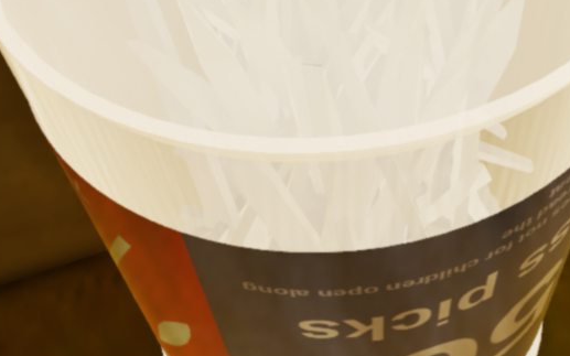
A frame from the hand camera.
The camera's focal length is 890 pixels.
Q1. The point at (502, 282) nearer to the lens than the point at (79, 288)? (yes/no)
A1. Yes

Q2. Which is farther from the spot the photo was taken from, the point at (256, 297) or the point at (56, 237)?
A2. The point at (56, 237)

Q3. For the point at (496, 267) and the point at (11, 233), which is farther from the camera?
A3. The point at (11, 233)

